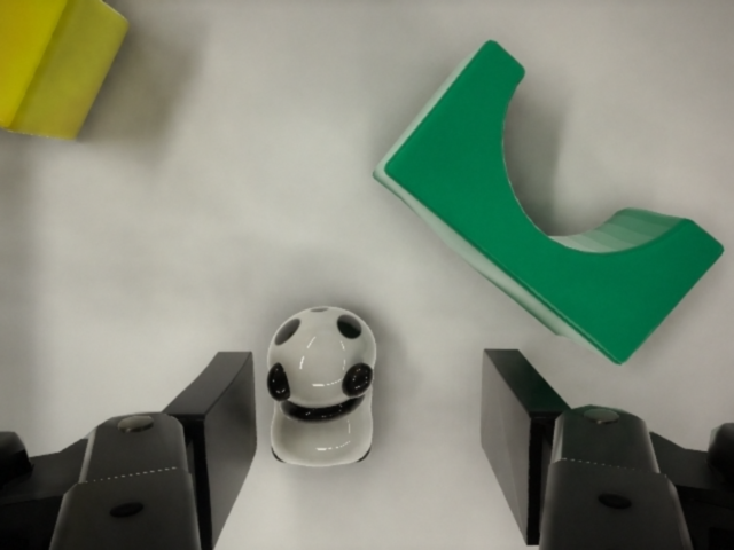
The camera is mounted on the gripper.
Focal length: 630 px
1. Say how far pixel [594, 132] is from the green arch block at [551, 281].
46mm
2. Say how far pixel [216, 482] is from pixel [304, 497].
63mm
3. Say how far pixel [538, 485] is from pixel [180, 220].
95mm
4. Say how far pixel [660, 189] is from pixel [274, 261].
91mm
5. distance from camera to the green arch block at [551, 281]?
117mm
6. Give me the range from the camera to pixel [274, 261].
145mm
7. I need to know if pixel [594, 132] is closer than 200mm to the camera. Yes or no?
yes
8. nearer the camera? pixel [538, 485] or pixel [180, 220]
pixel [538, 485]
